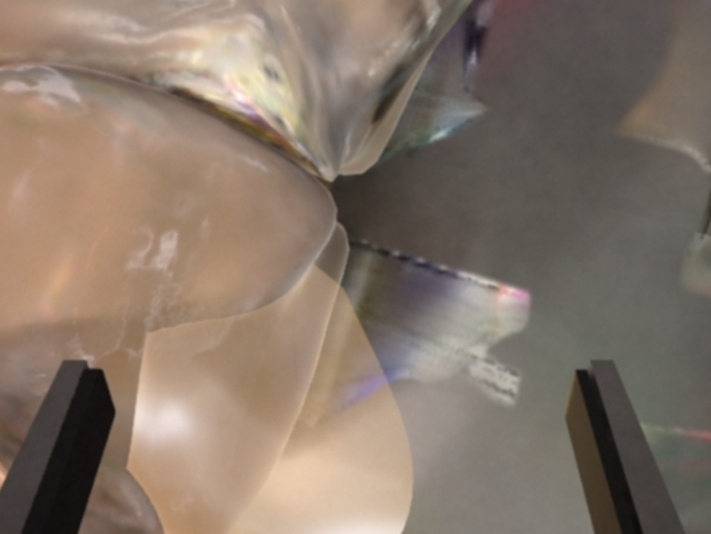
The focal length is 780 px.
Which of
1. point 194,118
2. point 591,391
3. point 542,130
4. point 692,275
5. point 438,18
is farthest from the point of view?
point 542,130

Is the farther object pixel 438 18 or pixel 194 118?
pixel 438 18

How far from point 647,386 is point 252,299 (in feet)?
0.65

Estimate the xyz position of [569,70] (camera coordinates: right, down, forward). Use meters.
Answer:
(0.112, -0.103, 0.405)

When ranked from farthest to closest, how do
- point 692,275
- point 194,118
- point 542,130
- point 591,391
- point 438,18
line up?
point 542,130
point 692,275
point 438,18
point 194,118
point 591,391

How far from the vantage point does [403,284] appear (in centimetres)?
42.5

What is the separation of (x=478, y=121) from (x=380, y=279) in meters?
0.10

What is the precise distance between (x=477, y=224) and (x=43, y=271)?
226 millimetres

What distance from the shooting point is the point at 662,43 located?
15.33 inches

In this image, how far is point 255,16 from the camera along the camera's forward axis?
0.869 feet

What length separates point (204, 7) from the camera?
27.8 cm

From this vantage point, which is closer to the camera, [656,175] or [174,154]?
[174,154]

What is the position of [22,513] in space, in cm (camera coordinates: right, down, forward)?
(-4.8, 3.6, 11.4)

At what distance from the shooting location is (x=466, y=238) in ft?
1.36

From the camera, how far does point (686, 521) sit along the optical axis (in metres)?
0.36

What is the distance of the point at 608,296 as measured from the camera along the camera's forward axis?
38.3 cm

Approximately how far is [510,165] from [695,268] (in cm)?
10.5

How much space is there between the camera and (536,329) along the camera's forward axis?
394 millimetres

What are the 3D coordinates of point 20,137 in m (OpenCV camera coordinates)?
(-0.106, -0.041, 0.247)

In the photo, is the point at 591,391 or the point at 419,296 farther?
the point at 419,296

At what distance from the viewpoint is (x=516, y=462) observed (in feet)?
1.28

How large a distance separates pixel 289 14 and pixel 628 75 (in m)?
0.20

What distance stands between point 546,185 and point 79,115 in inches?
9.67
